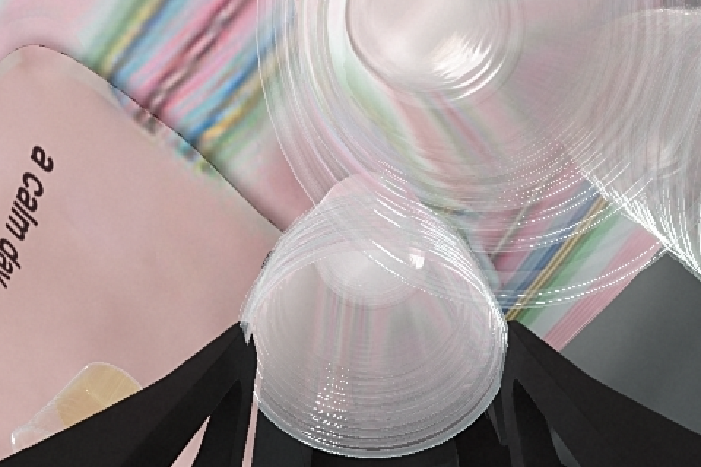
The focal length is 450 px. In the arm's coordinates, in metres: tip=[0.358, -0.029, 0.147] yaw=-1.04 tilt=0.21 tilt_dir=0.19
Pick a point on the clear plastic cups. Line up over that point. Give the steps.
Clear plastic cups: pixel (294, 362)
Where the gripper would land: (365, 246)
Gap right in the picture ≈ -0.023 m
Gap up in the picture ≈ -0.019 m
Picture right, in the arm's axes = (cos(yaw), sin(yaw)) = (cos(-1.04), sin(-1.04)) = (0.506, -0.862)
Picture up, in the arm's axes = (-sin(yaw), cos(yaw)) = (0.862, 0.506)
Move = gap right * picture right + gap up * picture up = -0.023 * (0.506, -0.862) + (-0.019) * (0.862, 0.506) = (-0.028, 0.010) m
Target = tip + move = (0.358, -0.029) + (-0.028, 0.010) = (0.330, -0.019) m
Distance to move = sqrt((-0.028)^2 + 0.010^2) = 0.030 m
Already lined up (within 0.02 m)? 0.030 >= 0.02, so no
